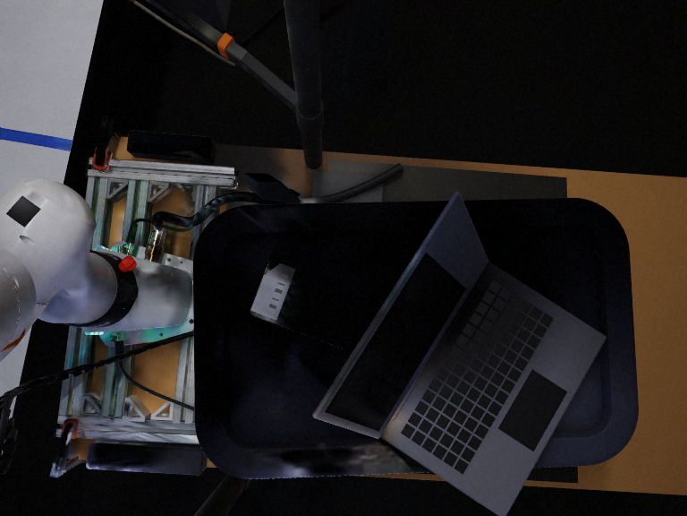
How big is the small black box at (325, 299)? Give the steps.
Real size ≈ 15.4 cm
Opposite edges: (262, 276), (364, 313)
Size in the image = √((364 - 262)² + (313 - 276)²) = 109 px
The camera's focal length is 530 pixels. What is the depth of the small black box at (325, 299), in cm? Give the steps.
Distance = focal length × real size / size in the image = 530 × 15.4 / 109 = 74.9 cm
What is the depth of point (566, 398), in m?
0.77
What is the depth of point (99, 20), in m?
1.09
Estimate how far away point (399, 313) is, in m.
0.63
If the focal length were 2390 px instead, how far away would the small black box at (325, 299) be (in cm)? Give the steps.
Distance = focal length × real size / size in the image = 2390 × 15.4 / 109 = 337.7 cm
